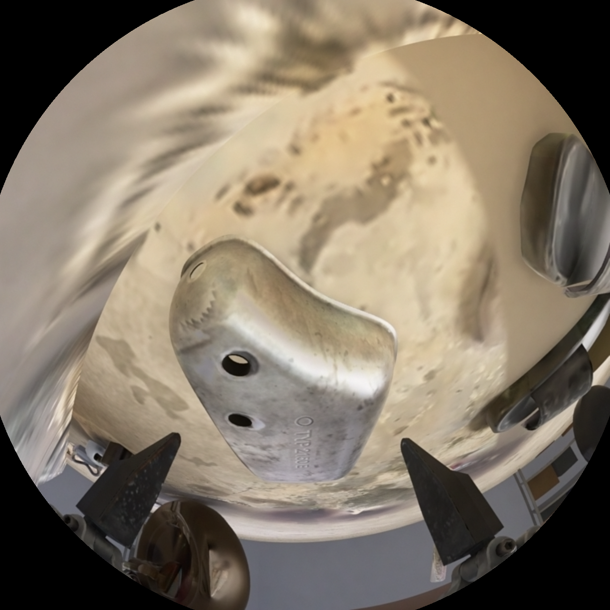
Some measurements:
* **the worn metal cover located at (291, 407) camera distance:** 8.4 centimeters
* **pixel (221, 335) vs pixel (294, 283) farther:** pixel (294, 283)
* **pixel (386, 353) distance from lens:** 9.5 centimeters
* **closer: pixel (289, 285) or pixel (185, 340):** pixel (185, 340)
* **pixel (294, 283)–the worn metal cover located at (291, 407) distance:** 5.2 centimeters
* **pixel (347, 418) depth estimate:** 9.1 centimeters
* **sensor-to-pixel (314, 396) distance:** 8.2 centimeters
